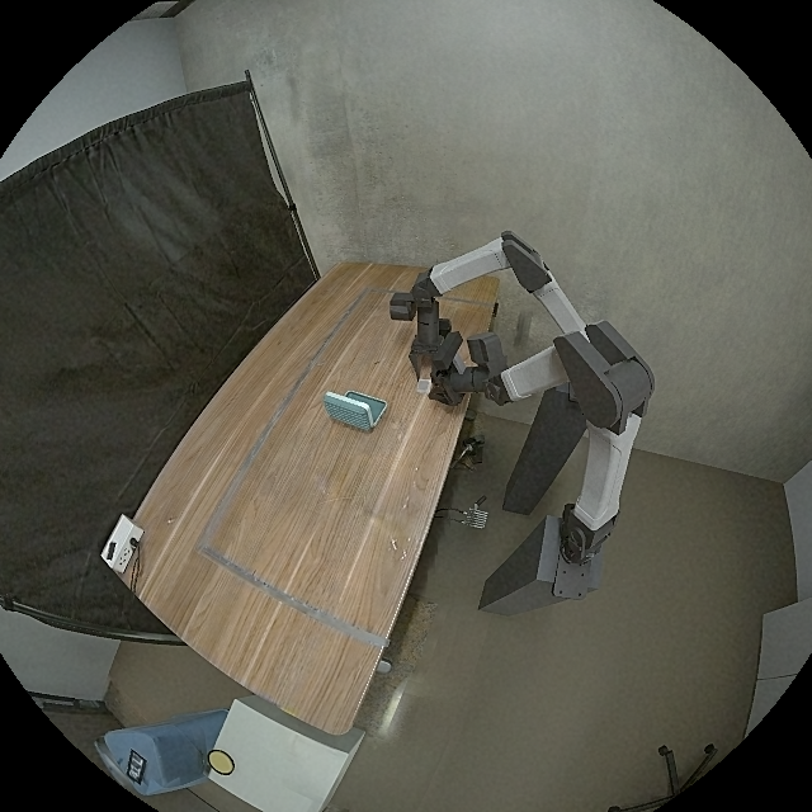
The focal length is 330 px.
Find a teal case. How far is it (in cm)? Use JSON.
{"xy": [350, 409], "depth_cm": 70.9}
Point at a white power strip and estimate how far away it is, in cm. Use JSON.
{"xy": [123, 544], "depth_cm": 54.5}
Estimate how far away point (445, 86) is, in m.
0.701
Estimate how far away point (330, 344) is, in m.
1.004
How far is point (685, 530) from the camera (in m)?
1.248
